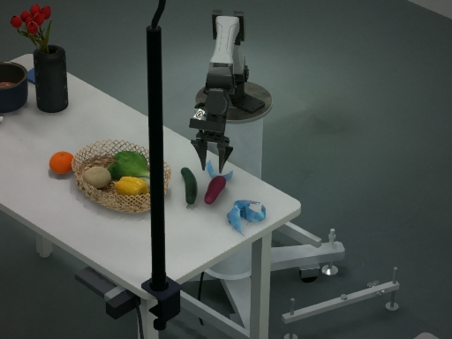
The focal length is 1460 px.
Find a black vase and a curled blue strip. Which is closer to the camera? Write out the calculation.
Black vase: at (46, 101), depth ≈ 441.4 cm
Curled blue strip: at (235, 216), depth ≈ 396.6 cm
Depths: 396.6 < 441.4
Closer to the camera: curled blue strip
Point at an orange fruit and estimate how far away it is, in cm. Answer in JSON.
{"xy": [60, 166], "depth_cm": 413.6}
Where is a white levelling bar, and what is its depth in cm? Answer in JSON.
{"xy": [390, 287], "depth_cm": 478.1}
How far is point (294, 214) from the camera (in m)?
4.039
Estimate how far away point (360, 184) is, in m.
5.451
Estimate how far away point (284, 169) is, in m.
5.533
